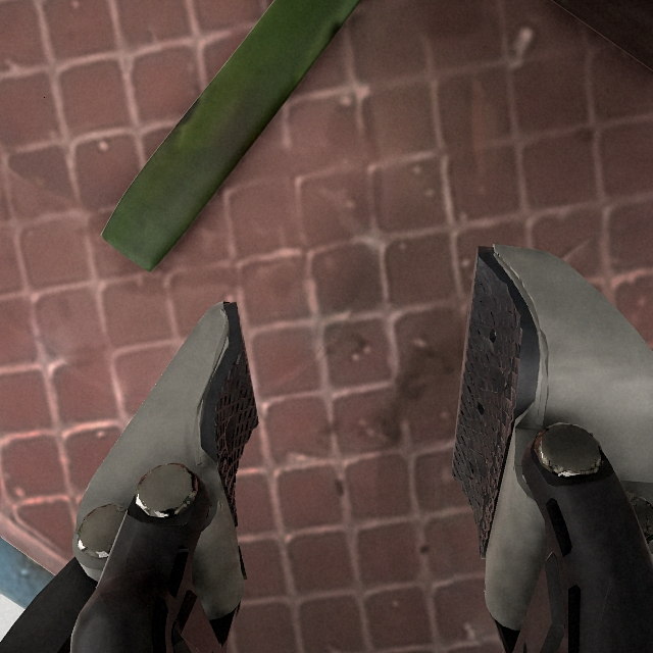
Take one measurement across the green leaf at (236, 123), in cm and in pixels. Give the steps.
True size: about 2.2 cm
Edge pixels: (200, 95), (257, 139)
Size in the image = sqrt((257 - 200)^2 + (139 - 95)^2) = 72 px
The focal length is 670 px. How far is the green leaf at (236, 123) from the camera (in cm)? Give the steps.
Distance = focal length * true size / size in the image = 670 * 2.2 / 72 = 20.5 cm
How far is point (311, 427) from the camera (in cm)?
22.1
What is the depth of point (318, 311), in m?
0.216
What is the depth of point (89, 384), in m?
0.224
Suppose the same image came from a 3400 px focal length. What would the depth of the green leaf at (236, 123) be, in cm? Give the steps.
Distance = focal length * true size / size in the image = 3400 * 2.2 / 72 = 103.9 cm
